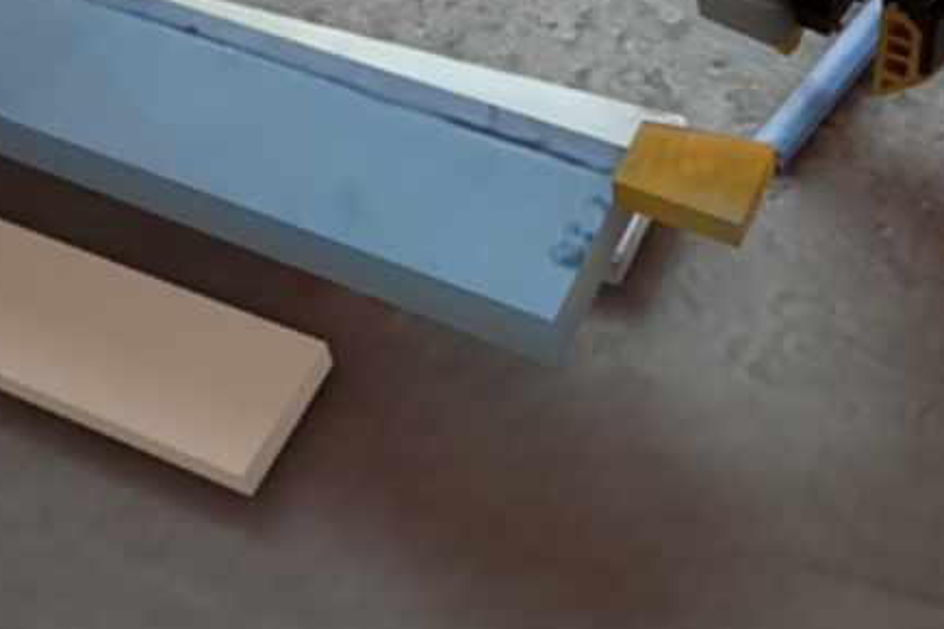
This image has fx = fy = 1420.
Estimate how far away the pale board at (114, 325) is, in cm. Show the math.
Physical size ≈ 6.6 cm
Edges: (78, 422), (135, 271)
Size in pixels = √((135 - 78)² + (422 - 271)²) = 161 px
Depth = focal length · physical size / size in pixels = 1420 · 6.6 / 161 = 58.2 cm
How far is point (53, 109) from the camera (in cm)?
56.5
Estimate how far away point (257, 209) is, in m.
0.525
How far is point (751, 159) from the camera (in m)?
0.516
